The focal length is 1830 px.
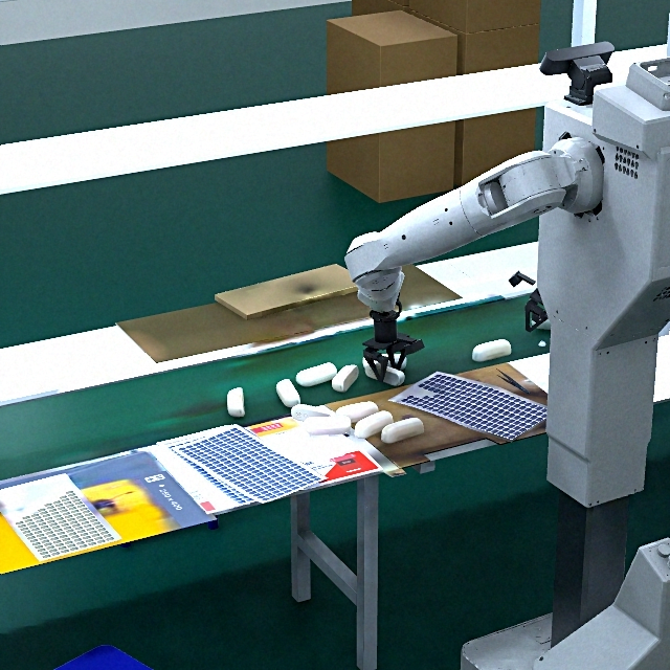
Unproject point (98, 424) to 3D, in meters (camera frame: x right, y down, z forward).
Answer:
(-0.554, 0.210, 4.292)

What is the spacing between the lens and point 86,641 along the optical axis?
4.849 metres

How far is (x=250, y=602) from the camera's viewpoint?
5.021 metres

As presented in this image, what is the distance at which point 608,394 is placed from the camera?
13.027 feet

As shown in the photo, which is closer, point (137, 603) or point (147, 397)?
point (147, 397)

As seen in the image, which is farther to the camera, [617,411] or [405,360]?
[405,360]

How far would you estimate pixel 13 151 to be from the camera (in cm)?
419.9

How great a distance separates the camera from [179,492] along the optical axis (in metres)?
3.987

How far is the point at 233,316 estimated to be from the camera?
486.0 cm

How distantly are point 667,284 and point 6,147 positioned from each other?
155.7cm

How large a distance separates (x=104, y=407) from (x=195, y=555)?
1.001 m

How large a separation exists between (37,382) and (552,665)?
56.25 inches

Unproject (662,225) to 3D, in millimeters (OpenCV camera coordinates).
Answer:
(652, -218, 3643)

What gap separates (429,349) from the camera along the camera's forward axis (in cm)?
467.8

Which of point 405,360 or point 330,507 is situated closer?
point 405,360

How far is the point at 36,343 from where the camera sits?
4.712 m

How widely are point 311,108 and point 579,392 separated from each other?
1043 mm

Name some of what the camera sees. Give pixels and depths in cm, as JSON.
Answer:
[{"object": "dark blue label sheet", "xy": [494, 417], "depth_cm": 431.1}, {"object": "printed packaging sheet", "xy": [337, 462], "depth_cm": 410.5}]
